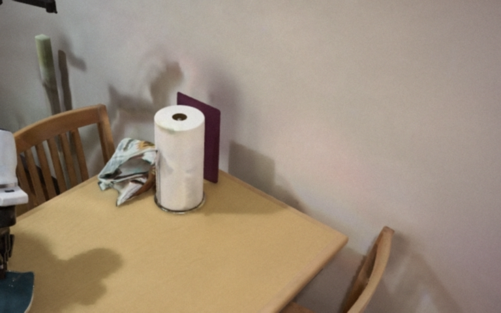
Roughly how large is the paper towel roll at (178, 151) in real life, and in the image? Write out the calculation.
True size ≈ 31.2 cm
Edge pixels: (177, 210), (179, 105)
Size in the image = sqrt((179 - 177)^2 + (210 - 105)^2) = 105 px
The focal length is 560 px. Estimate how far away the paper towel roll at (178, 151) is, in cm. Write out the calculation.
Depth = focal length * true size / size in the image = 560 * 31.2 / 105 = 166.4 cm
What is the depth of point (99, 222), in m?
1.606
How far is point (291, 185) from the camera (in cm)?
178.5
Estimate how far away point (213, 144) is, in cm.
171.8
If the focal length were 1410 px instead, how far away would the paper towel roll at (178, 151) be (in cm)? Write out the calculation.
Depth = focal length * true size / size in the image = 1410 * 31.2 / 105 = 419.0 cm
